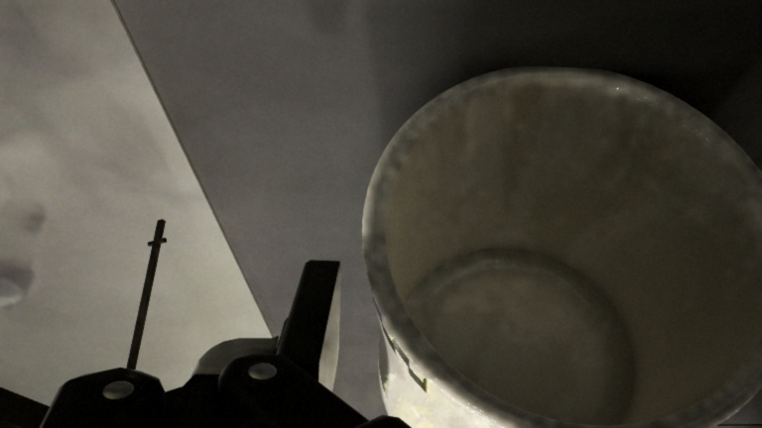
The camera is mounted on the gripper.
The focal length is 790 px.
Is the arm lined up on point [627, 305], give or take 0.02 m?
No

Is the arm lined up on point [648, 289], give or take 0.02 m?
No

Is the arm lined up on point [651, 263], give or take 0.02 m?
No

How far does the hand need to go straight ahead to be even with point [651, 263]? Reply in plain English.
I'd say 0.032 m.

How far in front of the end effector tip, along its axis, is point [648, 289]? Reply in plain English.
Something like 0.034 m.

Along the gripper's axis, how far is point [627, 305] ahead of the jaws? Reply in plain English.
0.044 m more.

